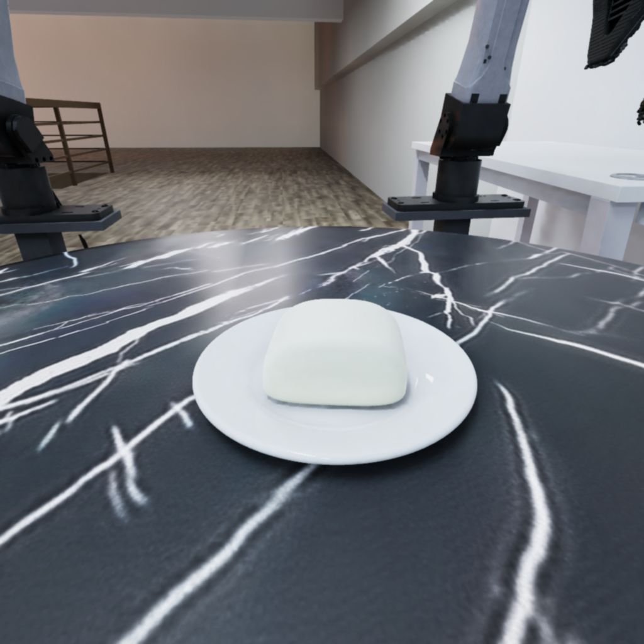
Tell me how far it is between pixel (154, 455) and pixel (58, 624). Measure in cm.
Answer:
Just about 7.1 cm.
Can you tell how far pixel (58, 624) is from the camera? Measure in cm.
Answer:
It's roughly 12.7 cm from the lens.
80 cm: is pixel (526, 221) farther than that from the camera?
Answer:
Yes.
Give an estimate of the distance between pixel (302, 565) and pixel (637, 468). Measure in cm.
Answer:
~15.0 cm
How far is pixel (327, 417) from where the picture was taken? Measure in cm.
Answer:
About 20.7 cm from the camera.
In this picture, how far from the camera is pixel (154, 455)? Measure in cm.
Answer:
About 19.0 cm from the camera.
